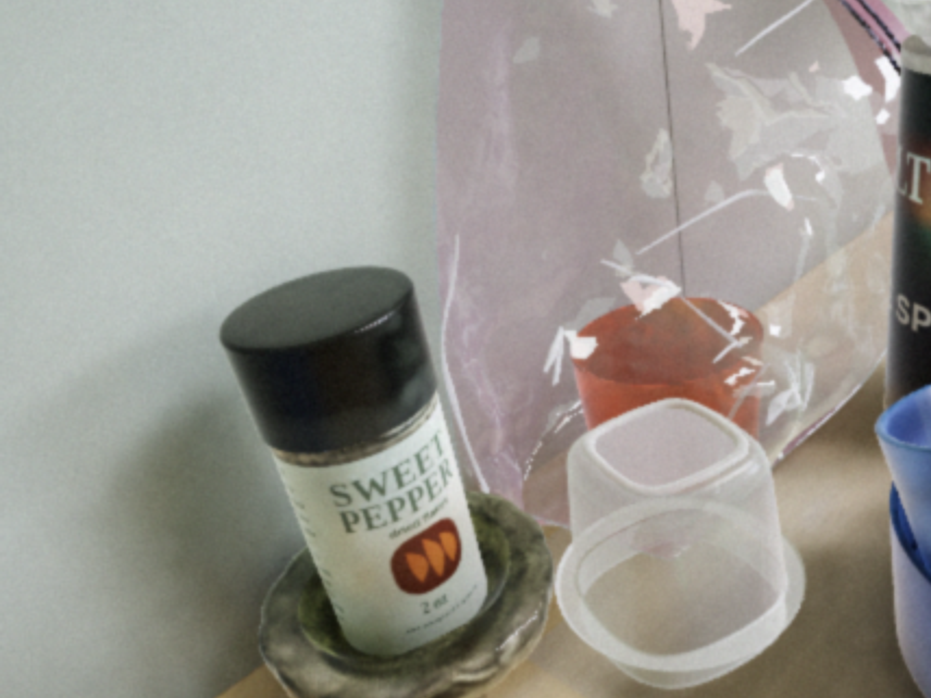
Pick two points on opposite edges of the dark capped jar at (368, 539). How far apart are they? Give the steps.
Real size ~ 4.5 cm
Edges: (313, 558), (467, 506)
Size in pixels = sqrt((467 - 313)**2 + (558 - 506)**2) = 163 px
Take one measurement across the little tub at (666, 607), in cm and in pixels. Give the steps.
Real size ~ 8.0 cm
Edges: (624, 413), (712, 680)
Size in pixels = sqrt((712 - 624)**2 + (680 - 413)**2) = 281 px
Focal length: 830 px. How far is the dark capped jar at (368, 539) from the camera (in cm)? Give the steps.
Depth = focal length * real size / size in pixels = 830 * 4.5 / 163 = 22.9 cm
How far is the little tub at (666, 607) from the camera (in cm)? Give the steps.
Depth = focal length * real size / size in pixels = 830 * 8.0 / 281 = 23.6 cm
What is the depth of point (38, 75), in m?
0.195
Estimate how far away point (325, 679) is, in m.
0.225
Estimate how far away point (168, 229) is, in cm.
22.6
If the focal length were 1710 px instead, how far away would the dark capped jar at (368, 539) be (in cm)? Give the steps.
Depth = focal length * real size / size in pixels = 1710 * 4.5 / 163 = 47.2 cm
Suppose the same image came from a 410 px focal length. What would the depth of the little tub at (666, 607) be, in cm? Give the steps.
Depth = focal length * real size / size in pixels = 410 * 8.0 / 281 = 11.7 cm
